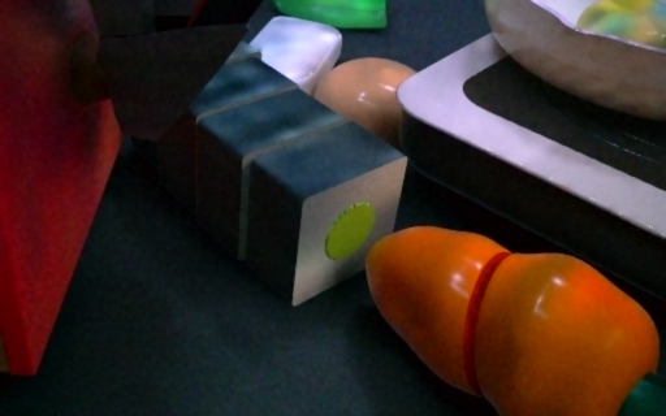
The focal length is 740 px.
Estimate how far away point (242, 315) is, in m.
0.20
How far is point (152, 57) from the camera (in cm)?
14.9
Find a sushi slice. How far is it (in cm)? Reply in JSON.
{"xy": [303, 255], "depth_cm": 19.3}
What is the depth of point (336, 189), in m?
0.19
